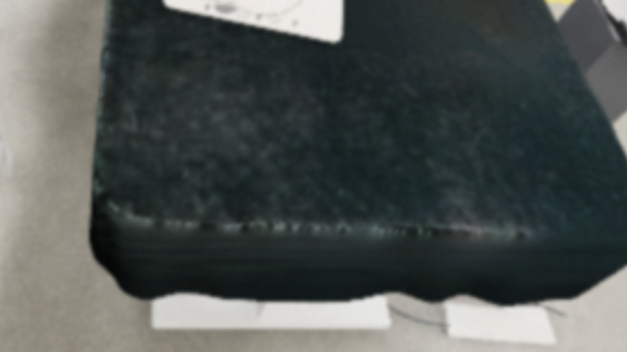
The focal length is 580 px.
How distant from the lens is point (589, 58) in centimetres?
106.2

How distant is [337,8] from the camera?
880mm

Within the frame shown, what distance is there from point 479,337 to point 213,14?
101.4cm

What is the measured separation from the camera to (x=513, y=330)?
57.85 inches

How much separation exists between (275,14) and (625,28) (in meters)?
0.573

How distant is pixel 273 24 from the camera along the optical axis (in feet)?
2.712

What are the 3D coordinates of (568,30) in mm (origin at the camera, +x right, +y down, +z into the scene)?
(453, -264, 1119)

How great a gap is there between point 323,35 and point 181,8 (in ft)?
0.673

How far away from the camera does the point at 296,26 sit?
2.741 ft

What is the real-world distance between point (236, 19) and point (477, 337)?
38.86 inches

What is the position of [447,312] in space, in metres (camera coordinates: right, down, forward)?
(0.310, 0.322, 1.449)

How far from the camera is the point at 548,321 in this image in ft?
4.951

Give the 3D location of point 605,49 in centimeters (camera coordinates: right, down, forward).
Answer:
(47.3, -21.1, 102.8)

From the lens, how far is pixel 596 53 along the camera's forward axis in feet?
3.437

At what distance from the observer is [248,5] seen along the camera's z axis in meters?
0.836

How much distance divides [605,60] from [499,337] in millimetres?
702

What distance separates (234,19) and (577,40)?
0.637 meters

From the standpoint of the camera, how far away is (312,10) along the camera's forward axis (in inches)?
34.00
